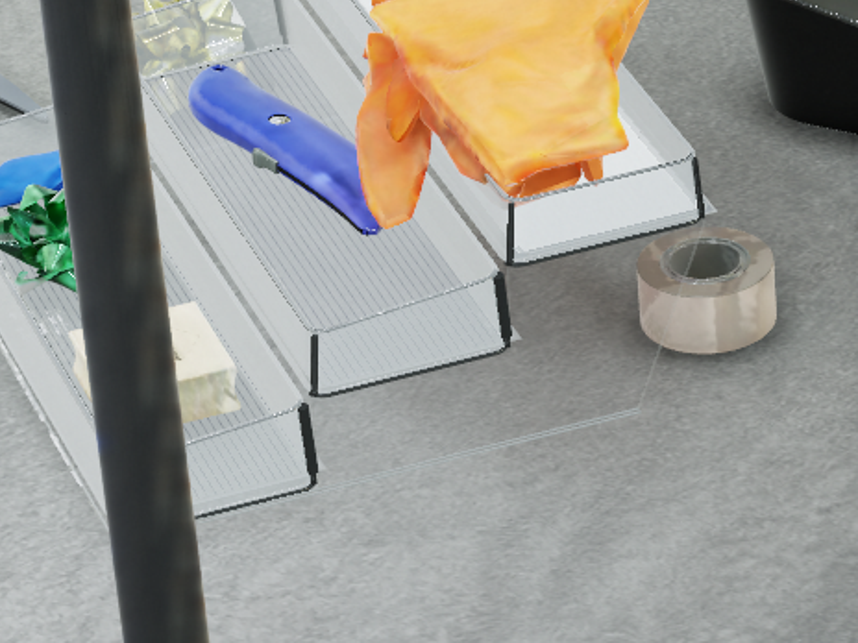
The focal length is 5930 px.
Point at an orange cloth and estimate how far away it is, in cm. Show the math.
Position in the image: (561, 32)
Opposite edges: (362, 82), (639, 19)
Size in pixels = sqrt((639 - 362)**2 + (82 - 19)**2) = 284 px
True size ~ 10.8 cm
Depth = focal length * true size / size in pixels = 5930 * 10.8 / 284 = 225.5 cm
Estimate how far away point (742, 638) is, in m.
2.024
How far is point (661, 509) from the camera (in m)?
2.096
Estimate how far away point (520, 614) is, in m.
2.049
